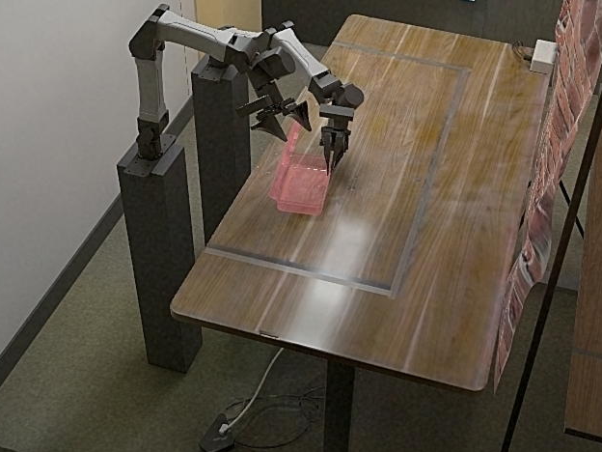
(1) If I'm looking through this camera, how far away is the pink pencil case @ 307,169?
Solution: approx. 2.38 meters
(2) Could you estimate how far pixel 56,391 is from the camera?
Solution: approx. 2.90 meters
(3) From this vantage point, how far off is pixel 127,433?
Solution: approx. 2.78 meters
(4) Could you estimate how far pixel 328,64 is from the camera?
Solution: approx. 2.79 meters
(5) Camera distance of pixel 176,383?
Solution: approx. 2.92 meters
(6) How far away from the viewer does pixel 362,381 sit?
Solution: approx. 2.93 meters
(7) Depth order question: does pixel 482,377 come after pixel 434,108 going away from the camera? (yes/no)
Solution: no
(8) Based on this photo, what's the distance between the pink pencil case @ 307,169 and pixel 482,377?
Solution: approx. 0.80 meters
